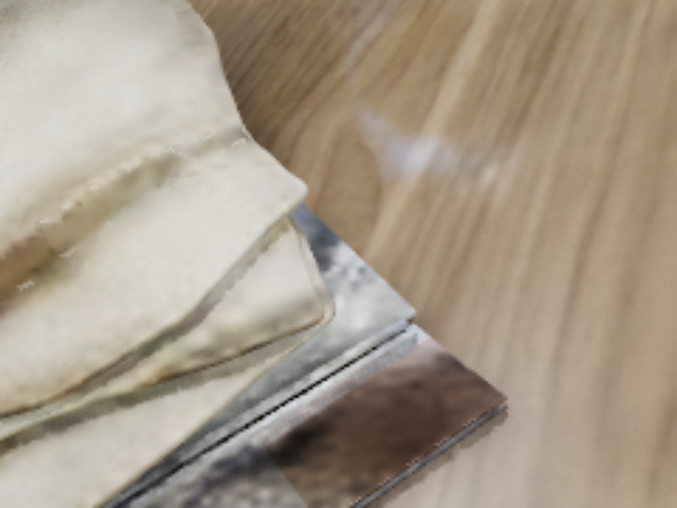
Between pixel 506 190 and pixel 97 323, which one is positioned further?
pixel 506 190

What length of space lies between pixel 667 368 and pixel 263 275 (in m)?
0.082

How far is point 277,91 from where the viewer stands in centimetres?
27.0

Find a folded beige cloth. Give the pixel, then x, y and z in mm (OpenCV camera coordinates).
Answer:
[100,196], at (-51, -12, 176)

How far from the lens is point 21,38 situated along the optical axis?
0.769 feet

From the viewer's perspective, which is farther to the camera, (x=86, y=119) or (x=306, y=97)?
(x=306, y=97)

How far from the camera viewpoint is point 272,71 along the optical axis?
279 mm

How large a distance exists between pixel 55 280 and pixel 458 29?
0.160m

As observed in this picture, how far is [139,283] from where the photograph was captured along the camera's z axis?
0.173m

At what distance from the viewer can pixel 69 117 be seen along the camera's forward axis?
0.195 meters

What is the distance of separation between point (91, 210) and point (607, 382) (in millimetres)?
111

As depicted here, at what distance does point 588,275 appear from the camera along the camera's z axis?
7.65 inches

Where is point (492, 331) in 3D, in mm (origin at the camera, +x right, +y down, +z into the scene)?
(33, 17, 188)

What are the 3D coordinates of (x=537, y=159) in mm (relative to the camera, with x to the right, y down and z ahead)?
(51, -25, 224)

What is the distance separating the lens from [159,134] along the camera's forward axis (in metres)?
0.189

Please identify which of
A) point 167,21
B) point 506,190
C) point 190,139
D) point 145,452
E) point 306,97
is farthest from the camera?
point 306,97

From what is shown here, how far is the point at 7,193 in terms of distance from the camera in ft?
0.580

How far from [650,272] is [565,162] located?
1.62 inches
